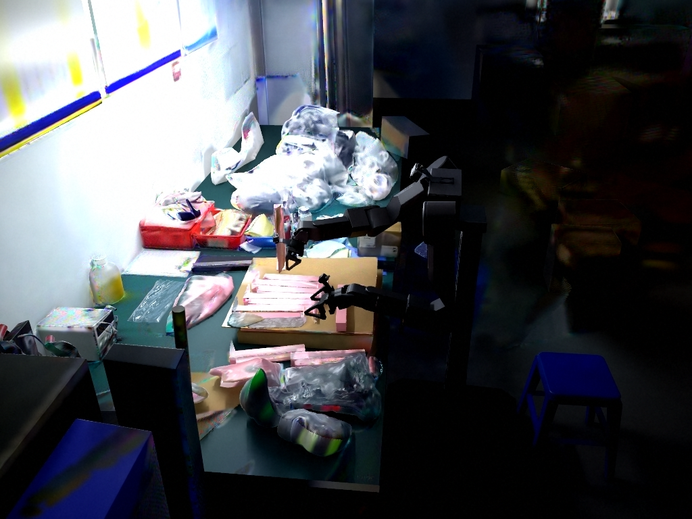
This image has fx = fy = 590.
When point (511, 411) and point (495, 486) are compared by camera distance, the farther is point (511, 411).
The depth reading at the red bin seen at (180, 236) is 2.97m.
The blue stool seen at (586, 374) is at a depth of 2.61m.
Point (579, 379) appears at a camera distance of 2.58m.
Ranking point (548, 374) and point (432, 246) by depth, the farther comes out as point (548, 374).
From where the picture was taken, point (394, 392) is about 2.83m away.
